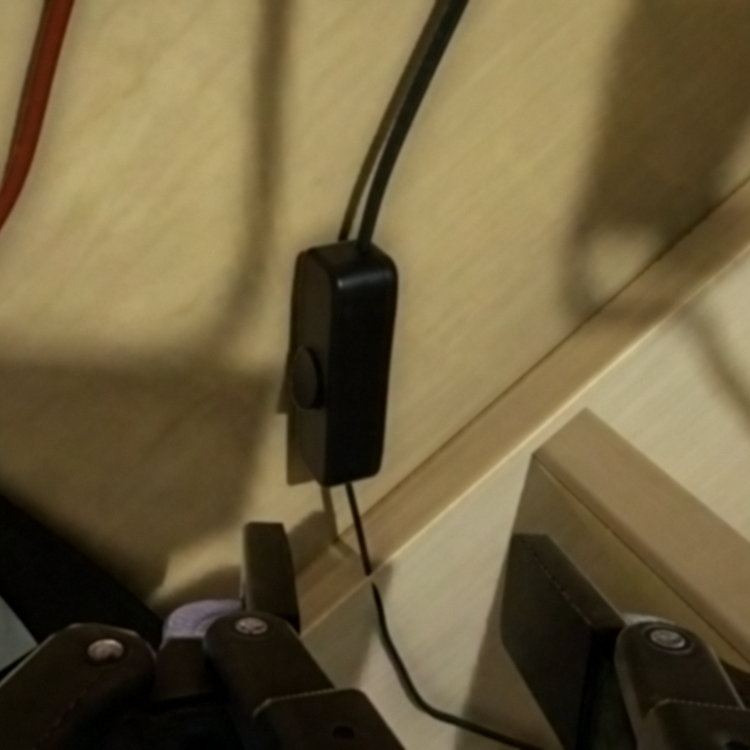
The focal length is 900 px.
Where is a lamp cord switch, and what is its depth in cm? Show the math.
Location: (338, 436)
Edges: (332, 487), (353, 239)
Apparent span = sqrt((353 - 332)^2 + (487 - 239)^2) = 249 px
Real span: about 5.8 cm
Distance from the camera = focal length * real span / apparent span = 900 * 5.8 / 249 = 21.0 cm
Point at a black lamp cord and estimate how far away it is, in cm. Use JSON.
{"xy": [436, 43], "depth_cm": 17.8}
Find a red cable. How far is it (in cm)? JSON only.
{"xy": [44, 59], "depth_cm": 14.3}
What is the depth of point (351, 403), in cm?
20.1
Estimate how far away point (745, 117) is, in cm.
22.9
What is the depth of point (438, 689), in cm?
28.1
